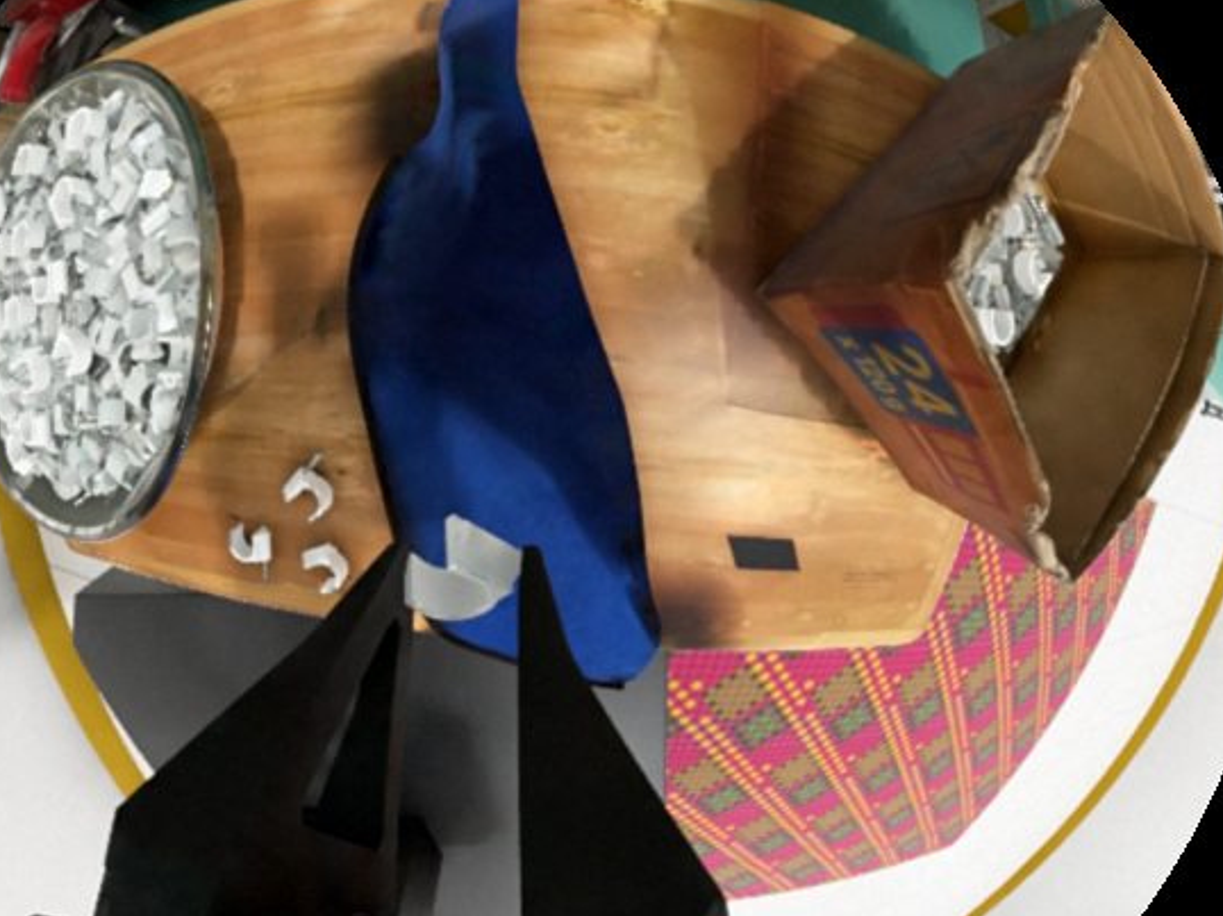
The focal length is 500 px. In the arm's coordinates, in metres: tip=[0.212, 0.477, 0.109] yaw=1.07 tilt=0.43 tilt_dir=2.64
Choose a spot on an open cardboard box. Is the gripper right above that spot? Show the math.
Open cardboard box: at (901, 273)
Going straight down, the gripper lands at: (510, 434)
Error right in the picture ~ 0.113 m
Error up in the picture ~ 0.069 m
Picture right, in the arm's axes = (cos(yaw), sin(yaw)) = (cos(1.07), sin(1.07)) = (0.480, 0.877)
Picture up, in the arm's axes = (-sin(yaw), cos(yaw)) = (-0.877, 0.480)
Move = error right * picture right + error up * picture up = 0.113 * (0.480, 0.877) + 0.069 * (-0.877, 0.480) = (-0.006, 0.132) m
New position = tip + move = (0.212, 0.477) + (-0.006, 0.132) = (0.206, 0.609) m
Length of the move = sqrt((-0.006)**2 + 0.132**2) = 0.132 m
Lined up (within 0.02 m)? 0.132 >= 0.02, so no
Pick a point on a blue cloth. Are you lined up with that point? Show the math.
Blue cloth: at (512, 321)
Going straight down, the gripper lands at: (510, 434)
Error right in the picture ~ 0.002 m
Error up in the picture ~ 0.048 m
Picture right, in the arm's axes = (cos(yaw), sin(yaw)) = (cos(1.07), sin(1.07)) = (0.480, 0.877)
Picture up, in the arm's axes = (-sin(yaw), cos(yaw)) = (-0.877, 0.480)
Move = error right * picture right + error up * picture up = 0.002 * (0.480, 0.877) + 0.048 * (-0.877, 0.480) = (-0.041, 0.025) m
New position = tip + move = (0.212, 0.477) + (-0.041, 0.025) = (0.171, 0.502) m
Length of the move = sqrt((-0.041)**2 + 0.025**2) = 0.048 m
Lined up (within 0.02 m)? 0.048 >= 0.02, so no
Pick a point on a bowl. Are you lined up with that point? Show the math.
Bowl: at (48, 505)
Going straight down, the gripper lands at: (510, 434)
Error right in the picture ~ -0.266 m
Error up in the picture ~ -0.020 m
Picture right, in the arm's axes = (cos(yaw), sin(yaw)) = (cos(1.07), sin(1.07)) = (0.480, 0.877)
Picture up, in the arm's axes = (-sin(yaw), cos(yaw)) = (-0.877, 0.480)
Move = error right * picture right + error up * picture up = -0.266 * (0.480, 0.877) + (-0.020) * (-0.877, 0.480) = (-0.110, -0.243) m
New position = tip + move = (0.212, 0.477) + (-0.110, -0.243) = (0.102, 0.234) m
Length of the move = sqrt((-0.110)**2 + (-0.243)**2) = 0.267 m
Lined up (within 0.02 m)? 0.267 >= 0.02, so no
